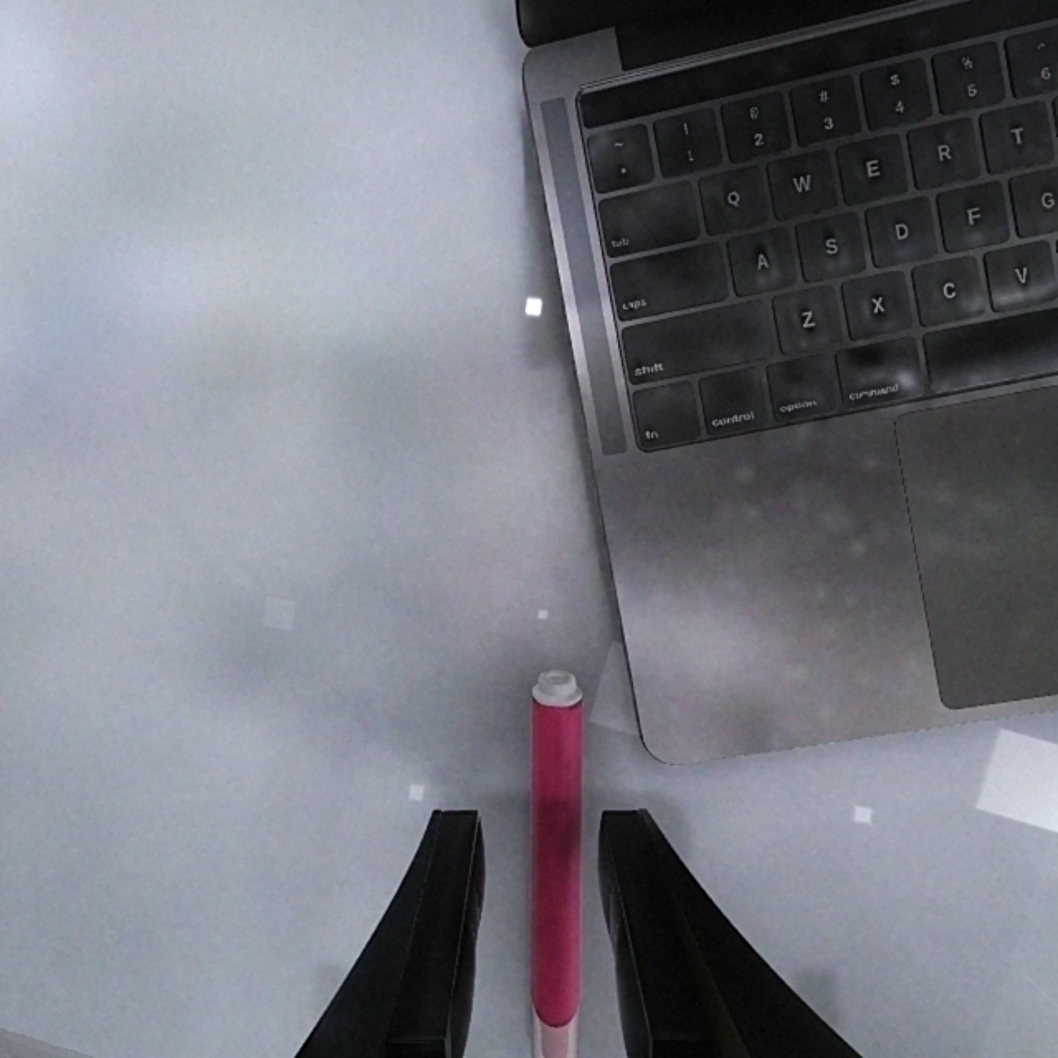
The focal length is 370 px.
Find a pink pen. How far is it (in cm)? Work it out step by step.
Position in the image: (559, 848)
Opposite edges: (557, 669), (557, 1027)
Apparent span = 1027 − 669 = 358 px
Physical span ≈ 9.8 cm
Depth = focal length × physical span / apparent span = 370 × 9.8 / 358 = 10.1 cm
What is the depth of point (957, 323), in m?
0.100
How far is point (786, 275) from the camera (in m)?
0.102
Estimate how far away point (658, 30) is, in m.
0.102
